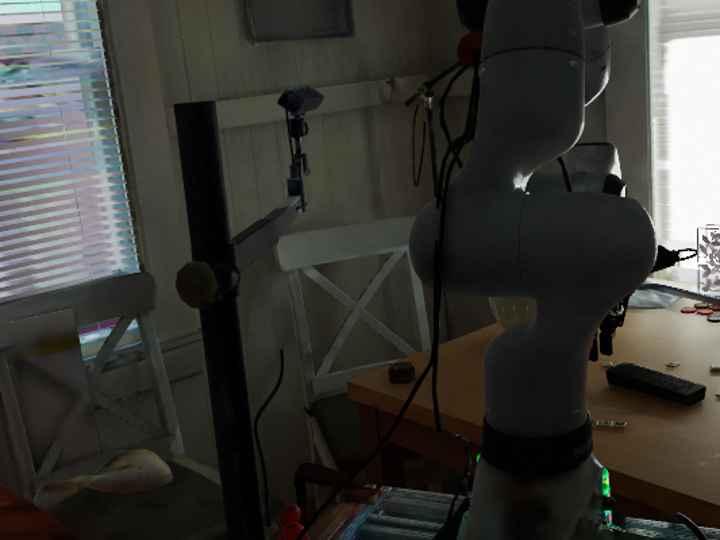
### Give an estimate of the distance between the large black remote at 674,386 and the spot at 231,278. [metres]
0.88 m.

### Guess how far the white chair at 328,415 is from the lens. [metres]
2.16 m.

### camera-to-spot at 156,382 minus camera-to-spot at 46,493? [metres]
0.67 m.

### Depth comparison between the spot at 231,278 and the large black remote at 674,386: which is farther?
The large black remote at 674,386.

### From where the camera is, is the spot at 134,473 the more distant one compared to the spot at 327,450? Reply YES or NO.
NO.

### Find the depth of the spot at 156,344. [metres]
2.02 m.

### Camera distance of the spot at 135,197? [metres]
2.07 m.

### Measure the white chair at 328,415 to the spot at 327,450, straight line. [metres]
0.11 m.

